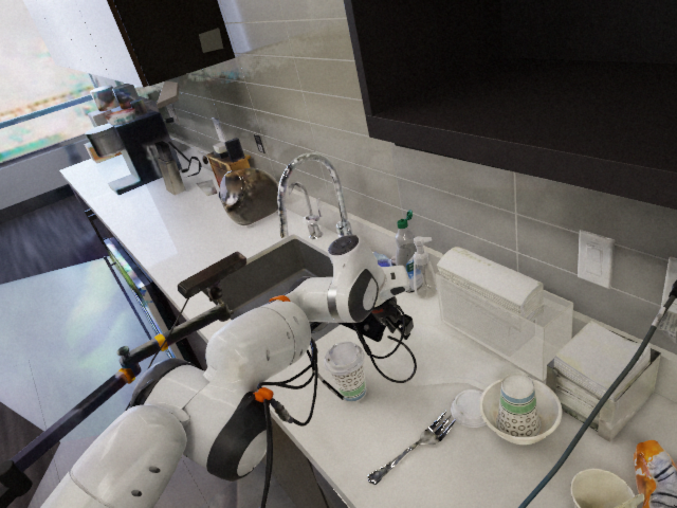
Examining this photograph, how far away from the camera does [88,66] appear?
2238 millimetres

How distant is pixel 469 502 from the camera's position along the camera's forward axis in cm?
87.6

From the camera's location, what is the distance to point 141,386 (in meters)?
0.71

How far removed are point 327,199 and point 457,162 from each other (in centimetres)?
70.4

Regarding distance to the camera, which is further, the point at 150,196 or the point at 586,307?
the point at 150,196

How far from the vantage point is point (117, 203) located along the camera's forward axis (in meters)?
2.55

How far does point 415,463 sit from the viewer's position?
965 millimetres

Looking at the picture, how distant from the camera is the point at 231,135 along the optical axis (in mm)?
2239

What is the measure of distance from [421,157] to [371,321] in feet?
1.47

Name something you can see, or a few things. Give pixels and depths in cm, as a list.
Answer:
- clear holder (509, 336): 107.9 cm
- folded paper towels (457, 256): 116.7 cm

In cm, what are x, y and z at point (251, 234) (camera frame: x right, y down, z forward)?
(-34.0, -7.7, 194.3)

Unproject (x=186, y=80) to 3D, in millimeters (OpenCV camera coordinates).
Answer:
(-716, -817, 2362)

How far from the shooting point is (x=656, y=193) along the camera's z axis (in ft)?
1.51

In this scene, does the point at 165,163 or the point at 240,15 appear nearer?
the point at 240,15

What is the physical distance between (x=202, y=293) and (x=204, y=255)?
26.0 centimetres

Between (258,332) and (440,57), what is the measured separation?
1.747 feet

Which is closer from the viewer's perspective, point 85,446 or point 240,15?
point 240,15

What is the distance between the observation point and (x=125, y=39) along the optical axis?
1.60m
